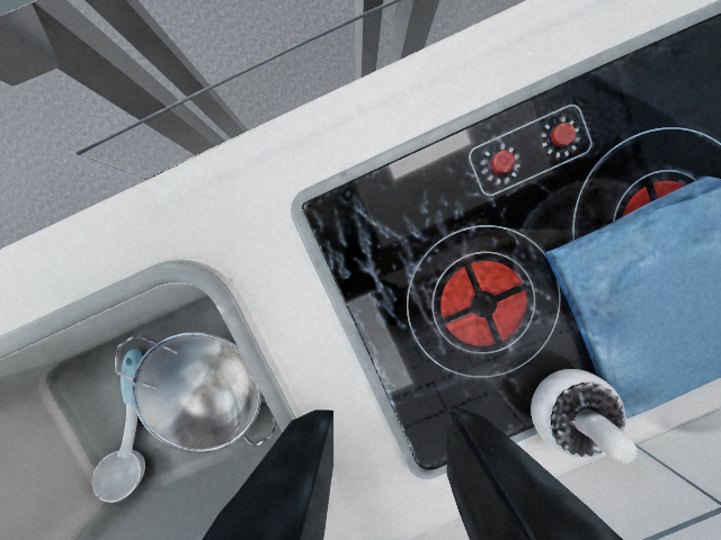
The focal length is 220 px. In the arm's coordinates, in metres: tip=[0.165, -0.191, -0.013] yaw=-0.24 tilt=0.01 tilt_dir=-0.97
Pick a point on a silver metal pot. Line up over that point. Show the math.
Silver metal pot: at (171, 383)
Going straight down, the gripper lands at: (374, 352)
Offset right in the image ≈ -0.172 m
Offset up in the image ≈ -0.051 m
Image right, in the arm's axes = (cos(yaw), sin(yaw)) = (cos(-0.24), sin(-0.24)) = (0.971, -0.238)
Image up, in the arm's axes = (-sin(yaw), cos(yaw)) = (0.238, 0.971)
Move = offset right · image right + offset up · image up = -0.172 · (0.971, -0.238) + (-0.051) · (0.238, 0.971) = (-0.179, -0.009) m
Goal = tip + move = (0.165, -0.191) + (-0.179, -0.009) = (-0.014, -0.200) m
Distance to move = √((-0.179)² + (-0.009)²) = 0.179 m
Lined up to begin with (within 0.02 m)? 0.179 ≥ 0.02, so no
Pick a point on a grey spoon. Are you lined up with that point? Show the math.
Grey spoon: at (131, 465)
Going straight down, the gripper lands at: (374, 352)
Offset right in the image ≈ -0.220 m
Offset up in the image ≈ -0.134 m
Image right, in the arm's axes = (cos(yaw), sin(yaw)) = (cos(-0.24), sin(-0.24)) = (0.971, -0.238)
Image up, in the arm's axes = (-sin(yaw), cos(yaw)) = (0.238, 0.971)
Move = offset right · image right + offset up · image up = -0.220 · (0.971, -0.238) + (-0.134) · (0.238, 0.971) = (-0.246, -0.078) m
Goal = tip + move = (0.165, -0.191) + (-0.246, -0.078) = (-0.081, -0.269) m
Distance to move = √((-0.246)² + (-0.078)²) = 0.258 m
Lined up (within 0.02 m)? 0.258 ≥ 0.02, so no
